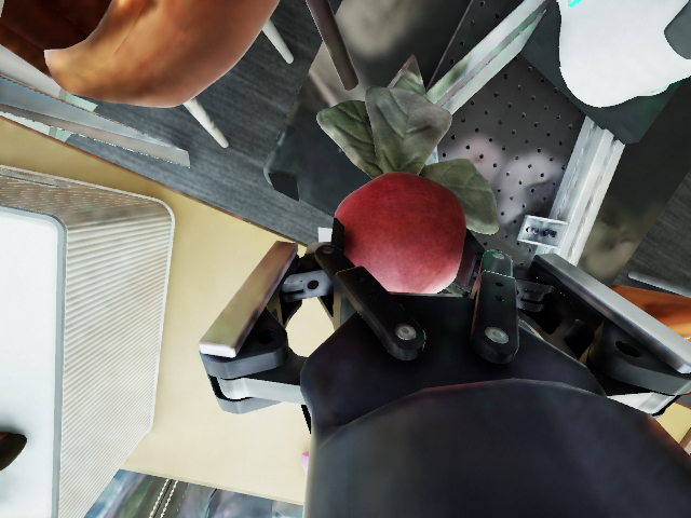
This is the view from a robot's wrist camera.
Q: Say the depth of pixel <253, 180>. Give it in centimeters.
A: 107.2
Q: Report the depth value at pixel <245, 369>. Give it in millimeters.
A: 76
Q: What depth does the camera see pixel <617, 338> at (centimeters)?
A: 8.3
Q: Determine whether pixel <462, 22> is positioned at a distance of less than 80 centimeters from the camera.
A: yes
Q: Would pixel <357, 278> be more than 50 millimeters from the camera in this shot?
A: yes
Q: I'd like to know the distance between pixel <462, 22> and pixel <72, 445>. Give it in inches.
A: 25.4
